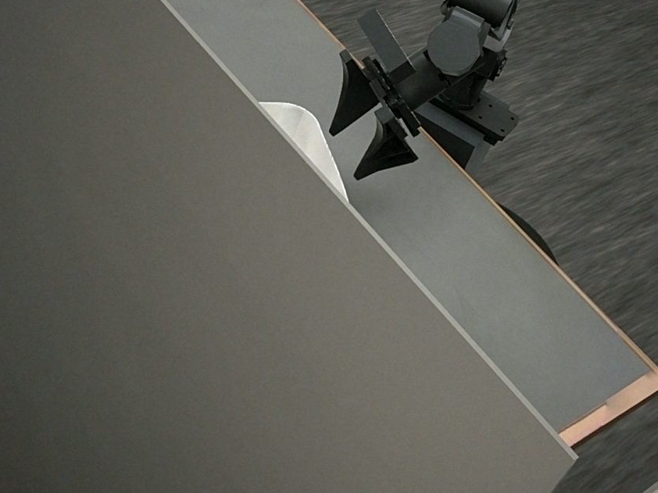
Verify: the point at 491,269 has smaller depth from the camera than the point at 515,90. Yes.
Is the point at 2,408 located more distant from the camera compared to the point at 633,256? No.
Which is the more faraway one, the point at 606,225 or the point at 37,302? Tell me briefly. The point at 606,225 sits farther back.
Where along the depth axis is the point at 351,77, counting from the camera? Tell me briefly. Depth: 1.43 m.
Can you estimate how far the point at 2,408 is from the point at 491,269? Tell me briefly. Straight line: 0.74 m.
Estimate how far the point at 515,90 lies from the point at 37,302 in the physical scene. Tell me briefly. Straight line: 2.11 m.
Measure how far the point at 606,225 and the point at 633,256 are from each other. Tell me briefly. Close to 0.11 m.
